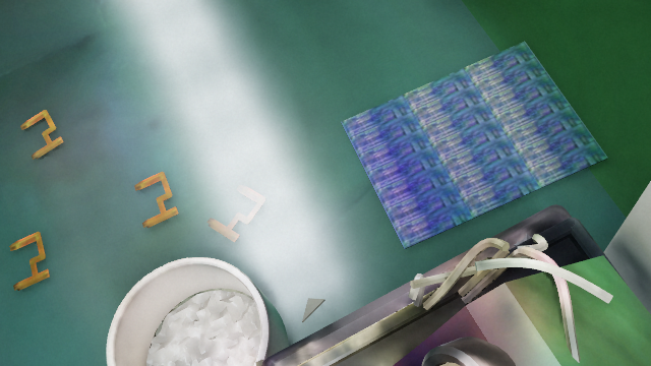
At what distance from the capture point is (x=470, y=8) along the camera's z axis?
0.457 metres

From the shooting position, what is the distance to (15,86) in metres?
0.491

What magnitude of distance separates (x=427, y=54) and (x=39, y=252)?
287 millimetres

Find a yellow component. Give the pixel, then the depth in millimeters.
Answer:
(38, 237), 431 millimeters

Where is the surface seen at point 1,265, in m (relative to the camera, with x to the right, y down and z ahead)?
(-0.210, 0.054, 0.428)

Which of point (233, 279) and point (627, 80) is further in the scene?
point (627, 80)

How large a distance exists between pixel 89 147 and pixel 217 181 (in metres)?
0.100

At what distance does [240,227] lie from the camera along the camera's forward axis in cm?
41.3

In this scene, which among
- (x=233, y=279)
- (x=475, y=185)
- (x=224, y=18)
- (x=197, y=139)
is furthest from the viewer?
(x=224, y=18)

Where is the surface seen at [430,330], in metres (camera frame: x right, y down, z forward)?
(0.043, 0.060, 0.267)

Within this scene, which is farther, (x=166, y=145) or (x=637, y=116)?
(x=166, y=145)

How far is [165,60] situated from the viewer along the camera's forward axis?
18.89 inches

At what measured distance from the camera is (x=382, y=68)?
0.447 meters

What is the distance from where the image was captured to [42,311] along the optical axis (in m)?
0.410

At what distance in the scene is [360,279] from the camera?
1.269 feet

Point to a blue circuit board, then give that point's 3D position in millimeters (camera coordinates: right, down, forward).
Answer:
(472, 134), at (92, -30, 413)

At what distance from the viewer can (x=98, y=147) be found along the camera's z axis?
1.496 ft

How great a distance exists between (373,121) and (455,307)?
0.185 meters

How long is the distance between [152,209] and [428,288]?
21.6 centimetres
